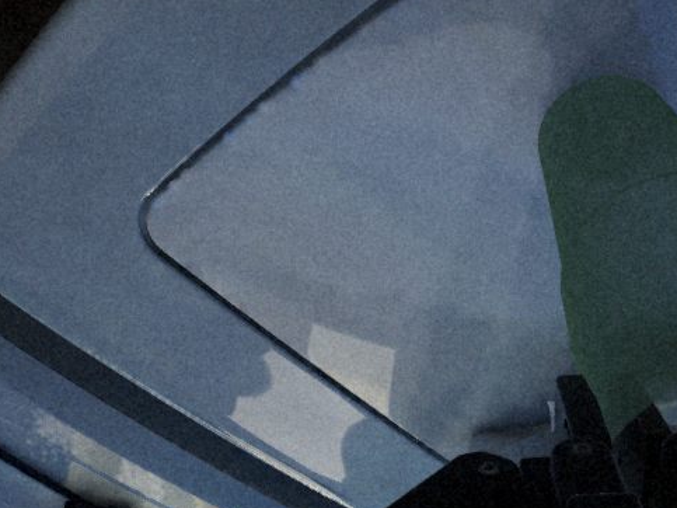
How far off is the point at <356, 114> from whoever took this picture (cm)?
Around 25.6 cm

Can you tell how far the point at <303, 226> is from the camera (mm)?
Around 291 mm

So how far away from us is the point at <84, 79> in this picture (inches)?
Around 9.9 in

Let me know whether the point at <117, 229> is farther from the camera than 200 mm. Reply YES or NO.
YES

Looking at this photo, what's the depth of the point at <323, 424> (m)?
Around 0.386 m

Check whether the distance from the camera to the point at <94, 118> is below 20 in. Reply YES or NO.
YES

